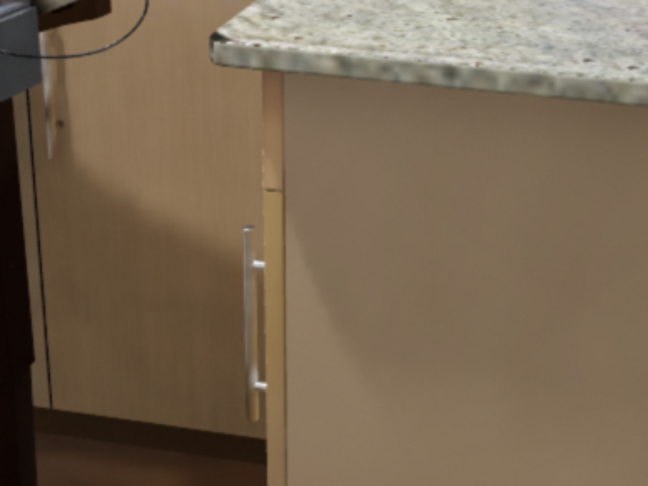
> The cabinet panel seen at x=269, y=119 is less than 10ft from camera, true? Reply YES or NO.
YES.
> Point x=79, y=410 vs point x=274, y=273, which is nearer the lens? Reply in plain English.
Point x=274, y=273.
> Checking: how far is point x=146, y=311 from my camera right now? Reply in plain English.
6.9ft from the camera.
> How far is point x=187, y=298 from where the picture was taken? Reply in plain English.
The camera is 6.8ft from point x=187, y=298.
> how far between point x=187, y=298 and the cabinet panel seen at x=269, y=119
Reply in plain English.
2.5ft
